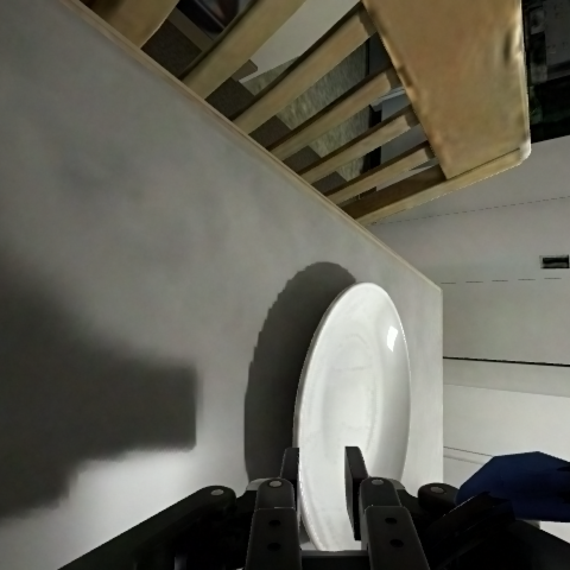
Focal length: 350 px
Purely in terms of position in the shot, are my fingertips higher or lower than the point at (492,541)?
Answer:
The fingertips are higher in the shot.
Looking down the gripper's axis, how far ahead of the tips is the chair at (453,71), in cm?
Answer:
The forward distance from the fingertips along the gripper's axis to the chair at (453,71) is 11.4 centimeters.
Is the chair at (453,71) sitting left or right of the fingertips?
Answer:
Aligning the TCP with the chair at (453,71) requires a shift to the right.
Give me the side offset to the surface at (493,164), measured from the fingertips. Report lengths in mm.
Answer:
Taken left-right from the claw, the surface at (493,164) is located 218 millimeters to the right.
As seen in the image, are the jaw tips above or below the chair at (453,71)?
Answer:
In the image, the jaw tips are below the chair at (453,71).
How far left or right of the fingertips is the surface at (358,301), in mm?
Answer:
The TCP must translate sideways to align with the surface at (358,301), by 32 millimeters to the right.
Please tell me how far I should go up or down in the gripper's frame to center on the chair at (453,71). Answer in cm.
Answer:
The up/down move of the end effector in its own frame that lines it up with the chair at (453,71) is 28.5 centimeters up.
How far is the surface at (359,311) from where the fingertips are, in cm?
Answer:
The straight-line distance between the gripper tips and the surface at (359,311) is 14.4 centimeters.
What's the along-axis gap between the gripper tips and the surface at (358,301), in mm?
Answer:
The surface at (358,301) lies ahead of the gripper tips, along the gripper axis, by 106 millimeters.
